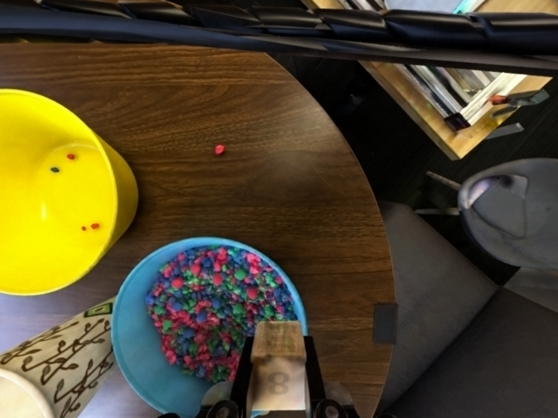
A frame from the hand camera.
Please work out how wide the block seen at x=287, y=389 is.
Approximately 2.6 centimetres
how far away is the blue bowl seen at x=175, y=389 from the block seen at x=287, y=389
Approximately 16.8 centimetres
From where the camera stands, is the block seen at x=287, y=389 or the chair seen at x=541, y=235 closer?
The block
